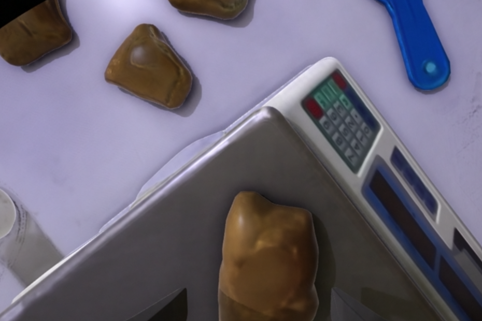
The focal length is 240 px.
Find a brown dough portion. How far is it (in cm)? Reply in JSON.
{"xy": [255, 297], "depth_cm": 11.6}
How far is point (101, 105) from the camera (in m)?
0.248
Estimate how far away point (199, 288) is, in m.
0.147
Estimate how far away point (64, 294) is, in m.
0.147
